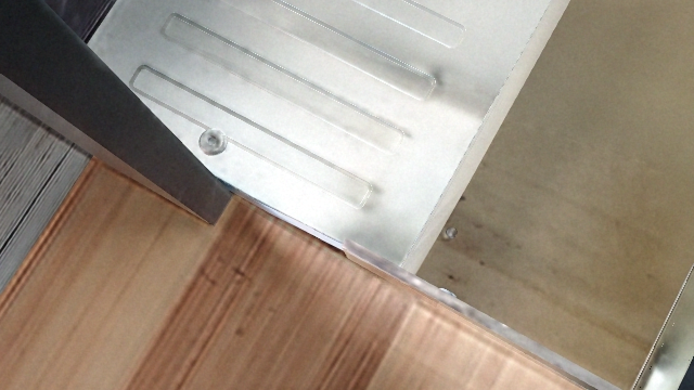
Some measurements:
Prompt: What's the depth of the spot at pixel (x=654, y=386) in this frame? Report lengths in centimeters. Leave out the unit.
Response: 26.6

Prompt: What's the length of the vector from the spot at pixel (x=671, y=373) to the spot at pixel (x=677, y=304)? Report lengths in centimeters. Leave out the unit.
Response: 2.5

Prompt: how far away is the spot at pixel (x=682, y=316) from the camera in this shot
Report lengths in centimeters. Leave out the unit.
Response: 27.1

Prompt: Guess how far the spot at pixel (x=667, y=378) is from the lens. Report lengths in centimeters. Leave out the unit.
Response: 26.7

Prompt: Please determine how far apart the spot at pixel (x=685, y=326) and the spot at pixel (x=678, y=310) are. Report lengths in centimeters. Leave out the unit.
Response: 0.6

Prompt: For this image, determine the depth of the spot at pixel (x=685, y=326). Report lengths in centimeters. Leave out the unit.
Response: 27.0

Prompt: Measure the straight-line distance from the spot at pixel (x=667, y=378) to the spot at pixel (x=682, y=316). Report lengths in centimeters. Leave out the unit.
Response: 2.4

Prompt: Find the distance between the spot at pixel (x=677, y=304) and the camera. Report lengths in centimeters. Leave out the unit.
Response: 27.2

